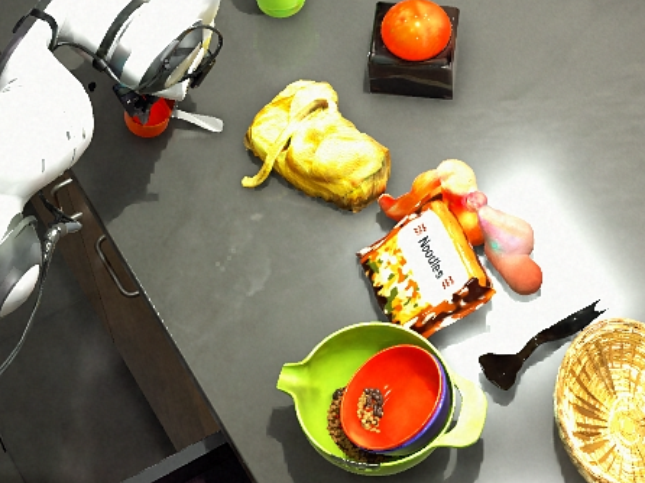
Say how far the point at x=466, y=191 is from the green bowl @ x=318, y=386.
A) 0.31m
B) 0.16m
=> A)
distance camera the point at x=611, y=366
A) 2.94m
B) 4.59m
=> A)
What is the direct line distance between the yellow bag @ x=347, y=181 and the point at x=369, y=369?
A) 0.03m
B) 0.06m
C) 0.25m
D) 0.13m
=> C)
The wicker basket @ x=624, y=433 — depth?
A) 1.37m
B) 2.90m
C) 0.65m
=> B)
